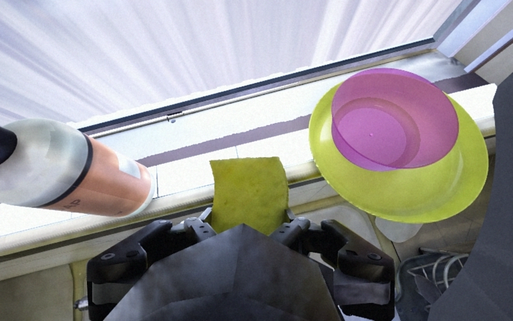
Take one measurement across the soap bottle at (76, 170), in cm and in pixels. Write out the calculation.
True size ~ 6.9 cm
Endpoints: (72, 212), (81, 132)
Apparent size = sqrt((81 - 72)**2 + (212 - 132)**2) = 81 px
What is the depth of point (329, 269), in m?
0.090
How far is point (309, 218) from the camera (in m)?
0.527
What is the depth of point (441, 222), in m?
0.451
